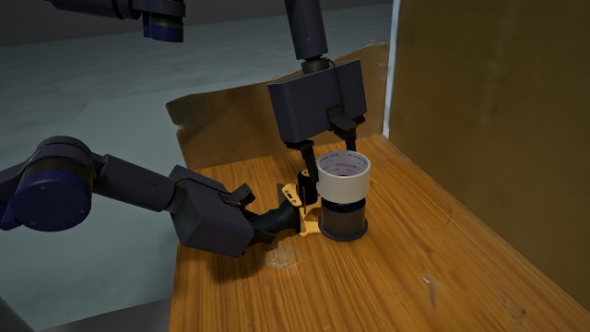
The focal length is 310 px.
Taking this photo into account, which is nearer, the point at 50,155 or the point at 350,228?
the point at 50,155

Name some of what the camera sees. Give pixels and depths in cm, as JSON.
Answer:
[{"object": "pale tape core", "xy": [342, 162], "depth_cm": 52.1}]

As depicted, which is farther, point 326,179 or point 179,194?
point 326,179

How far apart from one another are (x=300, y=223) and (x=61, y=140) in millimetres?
359

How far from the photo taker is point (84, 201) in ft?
0.881

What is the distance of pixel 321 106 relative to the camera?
0.432 meters

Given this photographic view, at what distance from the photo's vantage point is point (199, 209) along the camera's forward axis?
0.366 m

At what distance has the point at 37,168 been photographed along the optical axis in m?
0.263

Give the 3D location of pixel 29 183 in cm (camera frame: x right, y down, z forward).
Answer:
(-21.2, 1.4, 24.4)

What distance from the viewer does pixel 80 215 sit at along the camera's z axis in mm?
273

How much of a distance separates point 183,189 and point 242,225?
0.092 meters

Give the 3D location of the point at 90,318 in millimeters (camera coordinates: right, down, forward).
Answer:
(-618, 462, 925)

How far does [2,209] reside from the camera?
277 mm

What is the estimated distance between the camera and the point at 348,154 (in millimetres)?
510

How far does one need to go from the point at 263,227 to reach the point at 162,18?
45.8cm

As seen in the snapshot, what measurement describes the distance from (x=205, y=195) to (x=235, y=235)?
71mm

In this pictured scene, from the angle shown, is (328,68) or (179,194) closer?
(179,194)

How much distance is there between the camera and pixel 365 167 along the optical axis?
19.29 inches
